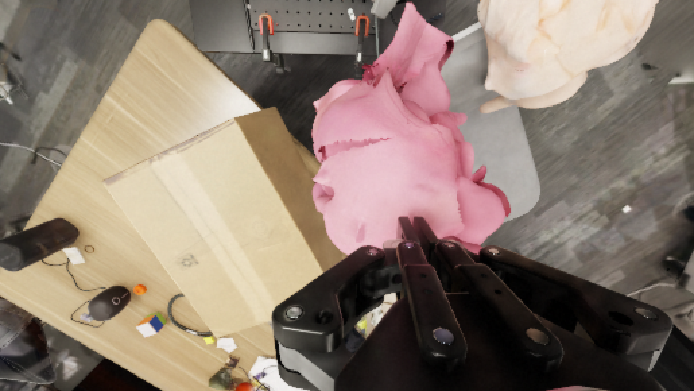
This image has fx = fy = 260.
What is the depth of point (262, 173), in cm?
54.1
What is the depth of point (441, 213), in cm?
17.4
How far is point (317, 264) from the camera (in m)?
0.611
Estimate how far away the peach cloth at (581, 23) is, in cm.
35.5
